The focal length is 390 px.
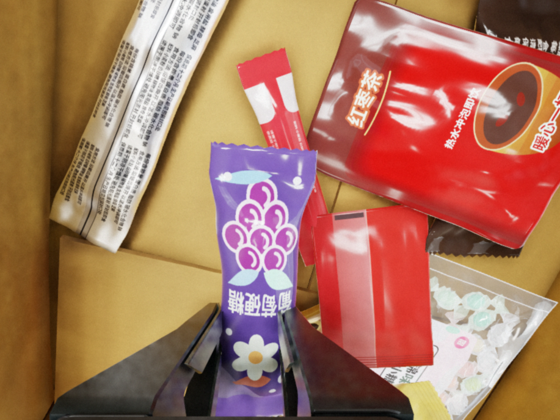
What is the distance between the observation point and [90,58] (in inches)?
6.58

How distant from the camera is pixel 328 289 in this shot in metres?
0.19

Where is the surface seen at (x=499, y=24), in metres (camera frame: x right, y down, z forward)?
(0.085, -0.071, 0.159)

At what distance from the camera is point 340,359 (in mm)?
95

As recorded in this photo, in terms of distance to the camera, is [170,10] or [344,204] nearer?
[170,10]

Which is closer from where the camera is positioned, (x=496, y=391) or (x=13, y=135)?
(x=13, y=135)

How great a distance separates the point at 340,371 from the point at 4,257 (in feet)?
0.46

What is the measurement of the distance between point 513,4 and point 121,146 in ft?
0.54

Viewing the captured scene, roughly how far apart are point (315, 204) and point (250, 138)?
1.68 inches

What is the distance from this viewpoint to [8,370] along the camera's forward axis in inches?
6.69

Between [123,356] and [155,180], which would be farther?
[123,356]

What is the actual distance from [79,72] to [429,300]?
0.19m

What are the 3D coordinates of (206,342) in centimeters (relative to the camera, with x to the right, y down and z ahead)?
(-2.2, 3.9, 11.1)

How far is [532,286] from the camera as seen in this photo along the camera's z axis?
207mm

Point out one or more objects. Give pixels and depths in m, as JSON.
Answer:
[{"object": "red stick sachet", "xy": [273, 96], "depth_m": 0.165}, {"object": "red flat packet", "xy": [369, 312], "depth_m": 0.187}, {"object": "red drink sachet", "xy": [434, 107], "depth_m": 0.160}]

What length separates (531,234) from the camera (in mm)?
199

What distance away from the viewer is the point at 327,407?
0.07 metres

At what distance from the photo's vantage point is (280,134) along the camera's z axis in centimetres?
17.0
